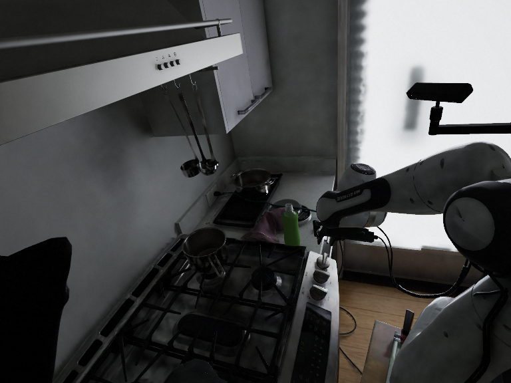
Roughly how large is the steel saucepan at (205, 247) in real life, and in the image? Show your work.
Actual span ≈ 19.0 cm
Endpoints: (202, 273), (208, 226)
Apparent span = sqrt((208 - 202)^2 + (273 - 226)^2) = 47 px
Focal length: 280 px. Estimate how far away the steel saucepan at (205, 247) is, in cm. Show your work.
Distance = focal length * actual span / apparent span = 280 * 19.0 / 47 = 113.2 cm
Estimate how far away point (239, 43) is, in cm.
72.8
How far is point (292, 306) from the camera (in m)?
0.90
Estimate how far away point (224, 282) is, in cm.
100.8
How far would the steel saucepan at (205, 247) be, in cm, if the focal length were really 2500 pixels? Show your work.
Distance = focal length * actual span / apparent span = 2500 * 19.0 / 47 = 1010.6 cm
